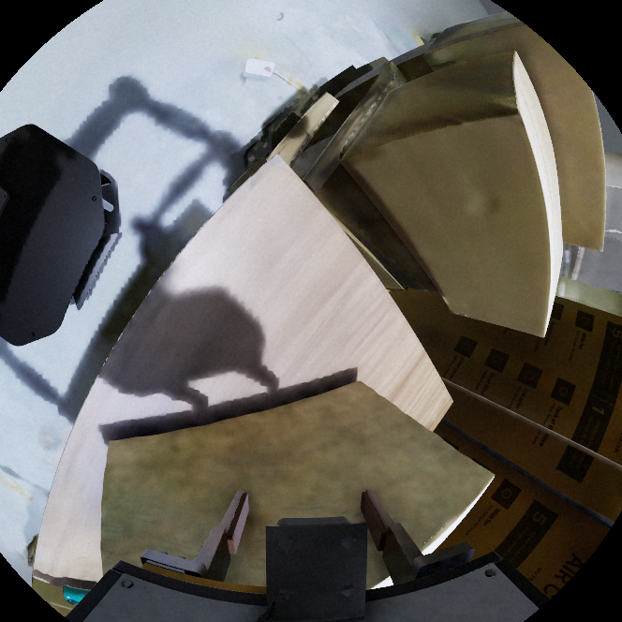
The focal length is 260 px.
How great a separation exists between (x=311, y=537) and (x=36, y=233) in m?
0.755

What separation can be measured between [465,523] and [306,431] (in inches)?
23.66

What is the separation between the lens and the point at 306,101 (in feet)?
1.997

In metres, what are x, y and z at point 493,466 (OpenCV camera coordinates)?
(0.473, 0.384, 0.461)

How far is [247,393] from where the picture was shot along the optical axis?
24.4 centimetres

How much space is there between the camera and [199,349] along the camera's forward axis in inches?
8.22

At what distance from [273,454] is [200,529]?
0.087 m

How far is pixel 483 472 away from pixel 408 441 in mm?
76

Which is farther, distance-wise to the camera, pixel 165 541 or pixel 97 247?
pixel 97 247

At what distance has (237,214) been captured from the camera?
19.7cm

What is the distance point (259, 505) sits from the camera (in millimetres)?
138

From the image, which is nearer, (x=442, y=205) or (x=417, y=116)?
(x=417, y=116)

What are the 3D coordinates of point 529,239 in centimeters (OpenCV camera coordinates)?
(30.3, -10.2, 25.9)

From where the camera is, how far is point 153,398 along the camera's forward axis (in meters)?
0.194

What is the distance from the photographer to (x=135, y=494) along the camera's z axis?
0.124 meters

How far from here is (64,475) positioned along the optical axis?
0.147m

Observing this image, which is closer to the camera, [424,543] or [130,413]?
[424,543]
